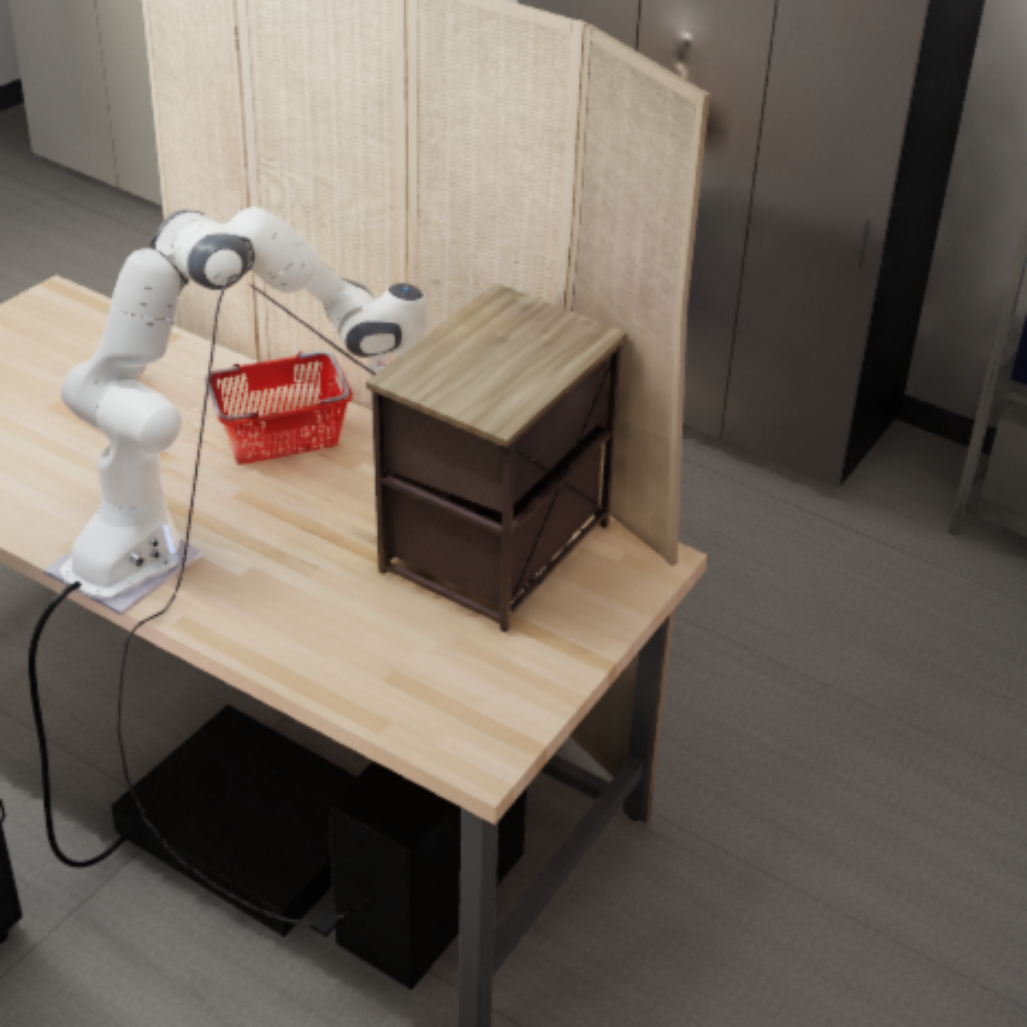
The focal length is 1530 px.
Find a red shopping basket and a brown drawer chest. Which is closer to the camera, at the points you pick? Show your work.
Red shopping basket: pixel (268, 439), depth ~ 331.7 cm
Brown drawer chest: pixel (497, 420), depth ~ 267.2 cm
Depths: 267.2 < 331.7
Closer: brown drawer chest
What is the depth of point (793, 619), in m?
4.121
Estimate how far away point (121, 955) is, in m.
3.120
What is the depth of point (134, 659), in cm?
379.3
